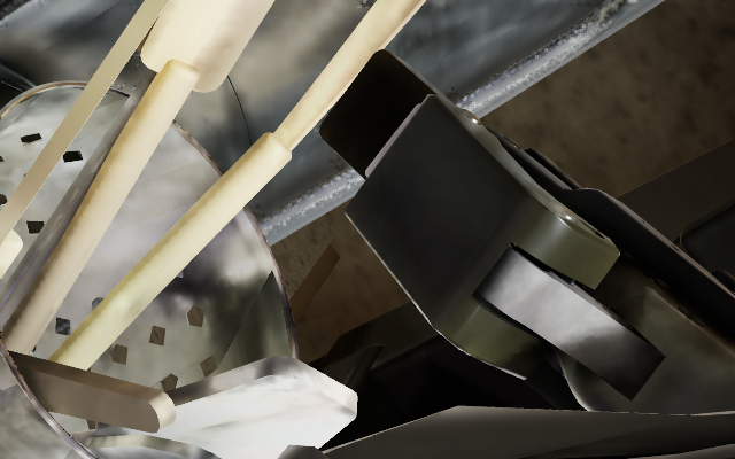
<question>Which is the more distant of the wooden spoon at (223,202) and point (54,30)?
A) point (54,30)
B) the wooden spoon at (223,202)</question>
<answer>A) point (54,30)</answer>
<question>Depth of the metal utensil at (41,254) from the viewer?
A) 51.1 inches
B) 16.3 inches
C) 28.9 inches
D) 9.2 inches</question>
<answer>C) 28.9 inches</answer>
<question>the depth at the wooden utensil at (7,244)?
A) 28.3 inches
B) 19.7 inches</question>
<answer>A) 28.3 inches</answer>
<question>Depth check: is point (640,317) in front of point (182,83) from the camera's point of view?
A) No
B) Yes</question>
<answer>B) Yes</answer>
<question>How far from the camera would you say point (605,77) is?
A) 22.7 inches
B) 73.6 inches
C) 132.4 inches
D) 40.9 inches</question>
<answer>D) 40.9 inches</answer>
